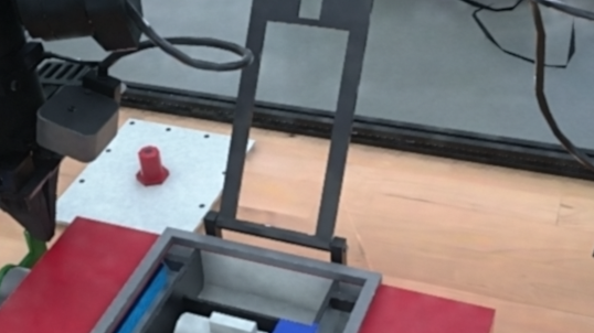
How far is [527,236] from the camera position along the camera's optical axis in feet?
2.469

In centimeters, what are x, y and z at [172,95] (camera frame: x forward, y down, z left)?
(90.8, -6.9, 12.0)

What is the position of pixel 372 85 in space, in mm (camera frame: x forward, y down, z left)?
(2527, -215, -199)

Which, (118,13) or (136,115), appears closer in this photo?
(118,13)

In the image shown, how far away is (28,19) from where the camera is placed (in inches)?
21.18

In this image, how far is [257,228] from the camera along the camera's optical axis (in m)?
0.633

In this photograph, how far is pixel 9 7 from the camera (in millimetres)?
558

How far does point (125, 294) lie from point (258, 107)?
33.0cm

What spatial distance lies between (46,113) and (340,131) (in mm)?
188

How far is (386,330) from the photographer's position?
576 mm

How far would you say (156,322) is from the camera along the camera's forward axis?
59.4cm

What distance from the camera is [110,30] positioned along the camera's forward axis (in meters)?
0.546

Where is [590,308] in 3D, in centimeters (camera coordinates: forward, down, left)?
(68.8, 10.2, -20.9)

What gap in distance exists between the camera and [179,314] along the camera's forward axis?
62.8cm

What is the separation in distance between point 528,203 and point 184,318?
1.067 feet

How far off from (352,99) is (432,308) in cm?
14.2

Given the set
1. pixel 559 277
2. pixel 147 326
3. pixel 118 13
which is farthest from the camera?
pixel 559 277

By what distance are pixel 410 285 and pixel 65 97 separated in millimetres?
295

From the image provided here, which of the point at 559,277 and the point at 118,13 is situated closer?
the point at 118,13

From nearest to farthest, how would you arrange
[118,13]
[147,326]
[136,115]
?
[118,13] < [147,326] < [136,115]

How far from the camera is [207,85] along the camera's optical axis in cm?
257.0

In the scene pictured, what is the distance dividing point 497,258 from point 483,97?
1.766m

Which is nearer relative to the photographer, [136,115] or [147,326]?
[147,326]
